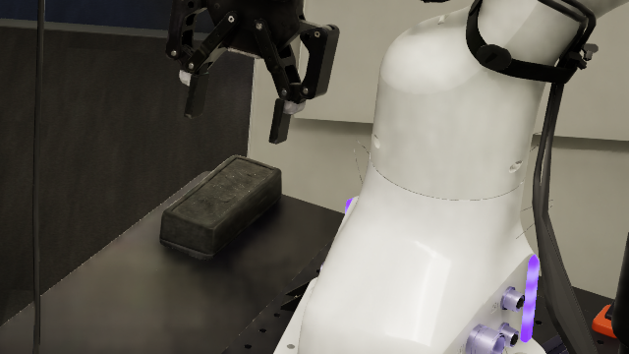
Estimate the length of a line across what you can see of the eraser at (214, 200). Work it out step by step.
True span ≈ 5.7 cm
Edge pixels: (199, 182), (242, 232)
Apparent span = √((242 − 199)² + (232 − 182)²) = 66 px
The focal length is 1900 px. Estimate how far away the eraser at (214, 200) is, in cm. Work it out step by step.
Depth = focal length × true span ÷ apparent span = 1900 × 5.7 ÷ 66 = 164.1 cm
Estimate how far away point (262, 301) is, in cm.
150.1
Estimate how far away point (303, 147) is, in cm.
207.1
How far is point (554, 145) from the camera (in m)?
2.073
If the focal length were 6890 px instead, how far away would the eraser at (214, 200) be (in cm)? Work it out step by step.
Depth = focal length × true span ÷ apparent span = 6890 × 5.7 ÷ 66 = 595.0 cm
